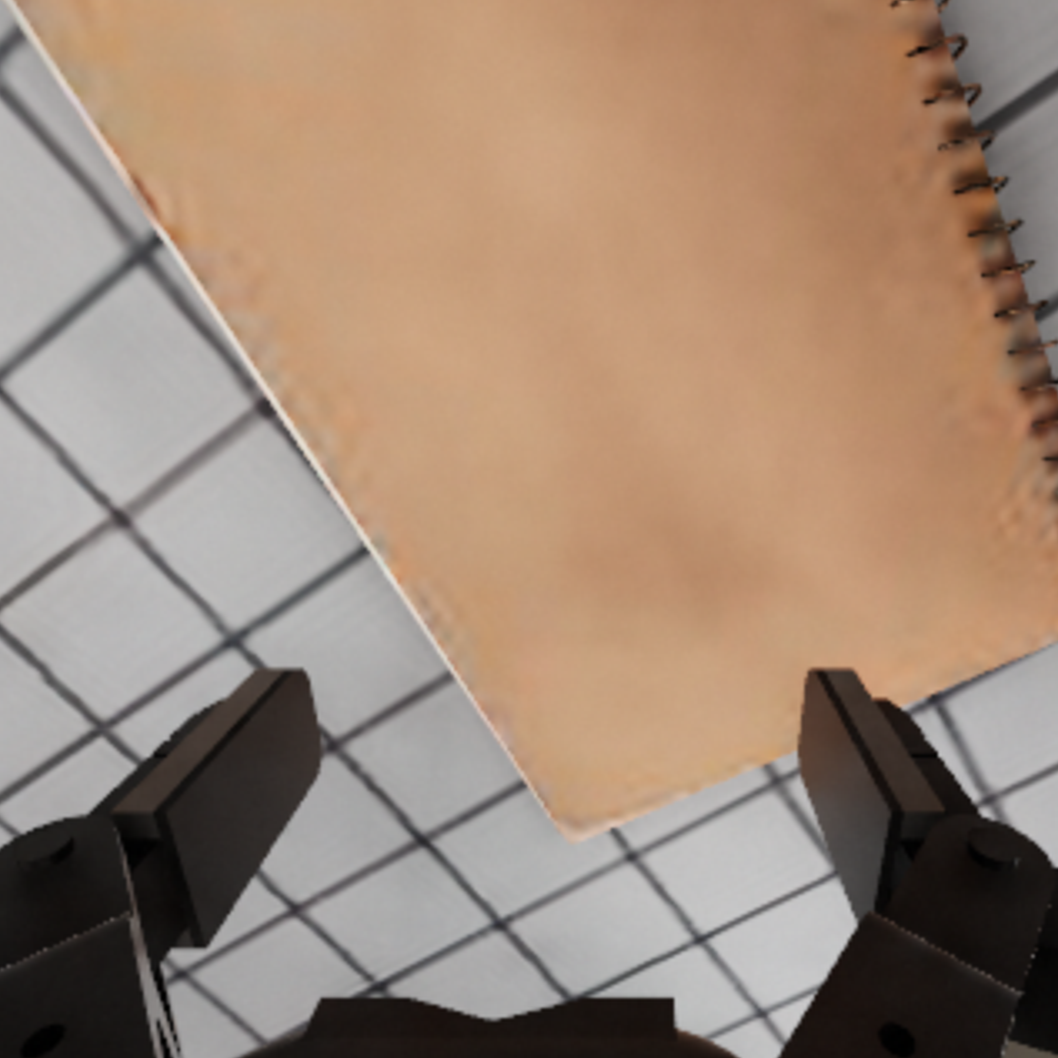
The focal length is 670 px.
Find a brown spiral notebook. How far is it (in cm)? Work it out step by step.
Pixel: (685, 408)
Edges: (270, 401), (967, 109)
Size in the image = sqrt((967 - 270)**2 + (401 - 109)**2) = 756 px
True size ~ 14.8 cm
Depth = focal length * true size / size in the image = 670 * 14.8 / 756 = 13.1 cm
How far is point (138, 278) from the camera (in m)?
0.146
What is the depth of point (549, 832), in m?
0.196
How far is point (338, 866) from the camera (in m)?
0.200
